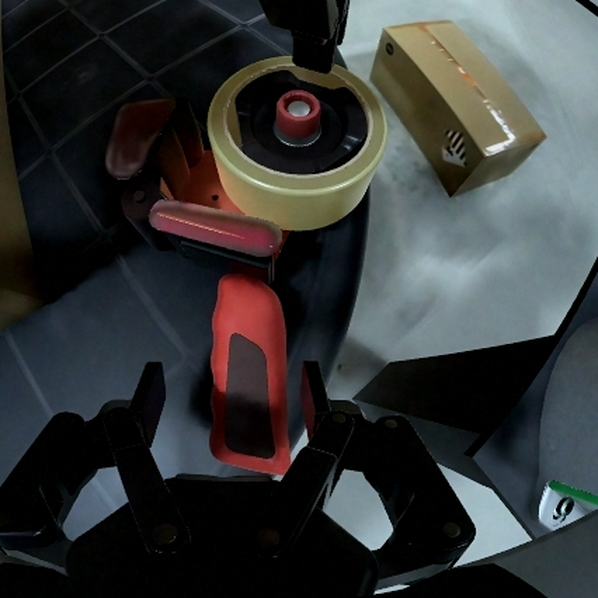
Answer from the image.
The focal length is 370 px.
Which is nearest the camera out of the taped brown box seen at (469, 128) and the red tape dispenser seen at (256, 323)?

red tape dispenser

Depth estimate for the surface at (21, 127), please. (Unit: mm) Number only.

237

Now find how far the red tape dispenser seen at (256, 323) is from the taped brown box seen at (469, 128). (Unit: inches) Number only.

35.8

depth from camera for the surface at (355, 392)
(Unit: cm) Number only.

89.8

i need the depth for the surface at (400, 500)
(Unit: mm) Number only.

112

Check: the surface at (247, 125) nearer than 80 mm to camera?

No.

